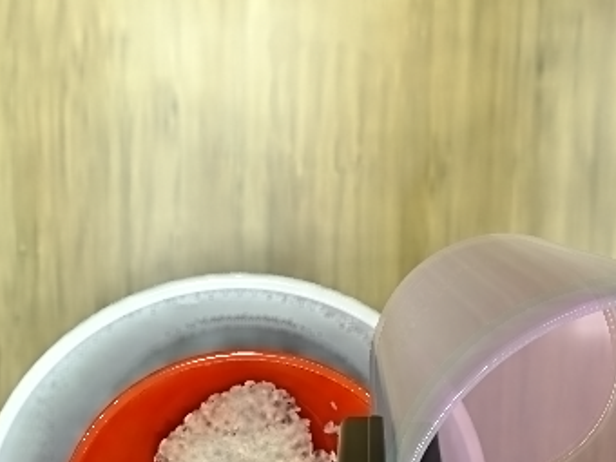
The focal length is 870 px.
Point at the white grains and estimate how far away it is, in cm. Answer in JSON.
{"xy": [254, 410], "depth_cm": 29.7}
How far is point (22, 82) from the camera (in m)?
0.292
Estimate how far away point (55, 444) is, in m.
0.280
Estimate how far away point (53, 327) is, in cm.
30.3
